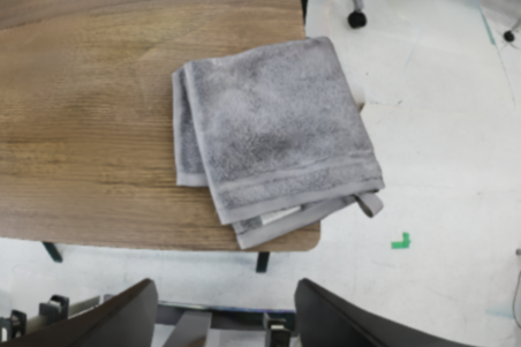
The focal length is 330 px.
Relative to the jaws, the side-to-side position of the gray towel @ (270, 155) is 1.6 in right.
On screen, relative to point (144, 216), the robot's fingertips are lower.
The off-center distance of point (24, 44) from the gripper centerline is 10.4 in left.
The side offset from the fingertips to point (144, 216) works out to 3.0 in left.
